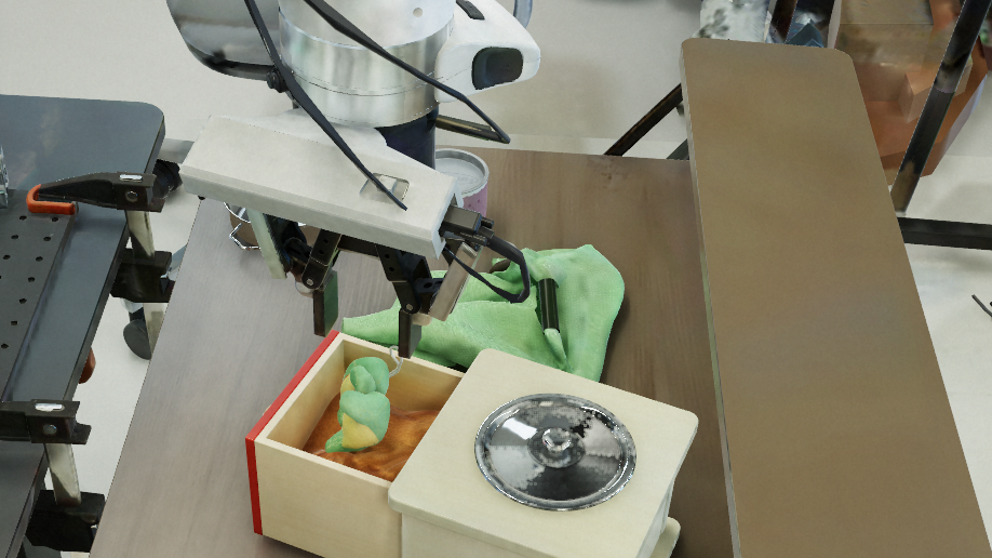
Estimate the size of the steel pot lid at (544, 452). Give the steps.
Actual span ≈ 9.9 cm
Edge pixels: (474, 452), (636, 452)
Apparent span = 636 - 474 = 162 px
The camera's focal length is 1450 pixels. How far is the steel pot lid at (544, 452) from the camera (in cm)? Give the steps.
Depth = focal length · actual span / apparent span = 1450 · 9.9 / 162 = 88.6 cm
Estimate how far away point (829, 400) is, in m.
0.92
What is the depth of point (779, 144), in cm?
113.2
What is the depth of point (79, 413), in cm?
201.6
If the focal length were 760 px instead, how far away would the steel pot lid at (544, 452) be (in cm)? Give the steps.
Depth = focal length · actual span / apparent span = 760 · 9.9 / 162 = 46.4 cm
